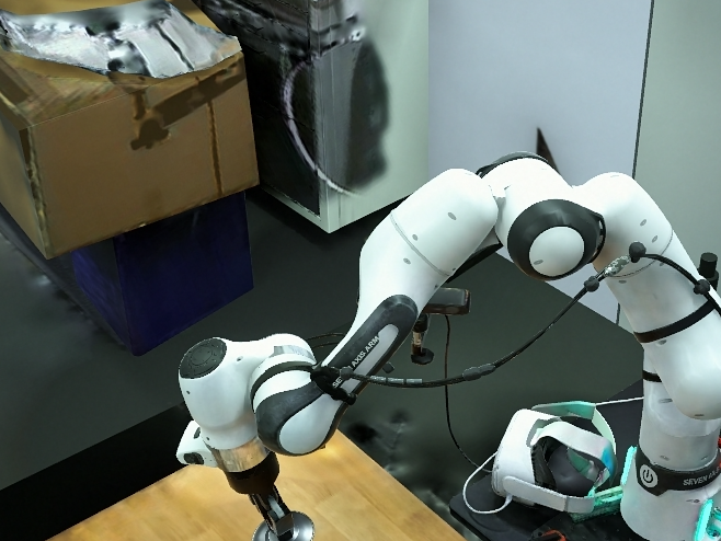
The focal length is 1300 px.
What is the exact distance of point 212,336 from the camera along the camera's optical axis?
3730mm

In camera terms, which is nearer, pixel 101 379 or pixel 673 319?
pixel 673 319

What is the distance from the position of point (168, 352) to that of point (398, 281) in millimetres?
2177

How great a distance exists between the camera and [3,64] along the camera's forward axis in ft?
10.837

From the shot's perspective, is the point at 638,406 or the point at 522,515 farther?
the point at 638,406

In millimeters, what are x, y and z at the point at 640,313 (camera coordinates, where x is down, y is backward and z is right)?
(57, -1704, 368)

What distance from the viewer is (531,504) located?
205.3 cm

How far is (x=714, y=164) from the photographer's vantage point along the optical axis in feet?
10.487

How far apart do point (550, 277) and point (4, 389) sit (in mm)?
2347

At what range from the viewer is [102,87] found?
3188 mm

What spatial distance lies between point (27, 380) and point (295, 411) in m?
2.175

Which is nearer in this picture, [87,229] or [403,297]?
[403,297]

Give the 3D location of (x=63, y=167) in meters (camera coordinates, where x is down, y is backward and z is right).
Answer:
(-0.251, -3.136, -0.720)

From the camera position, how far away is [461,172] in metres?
1.607

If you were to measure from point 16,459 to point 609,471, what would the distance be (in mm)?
1830

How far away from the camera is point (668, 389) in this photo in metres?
1.723

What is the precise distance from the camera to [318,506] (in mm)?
2096

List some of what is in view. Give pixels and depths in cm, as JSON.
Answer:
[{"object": "headset", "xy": [541, 433], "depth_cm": 206.7}]
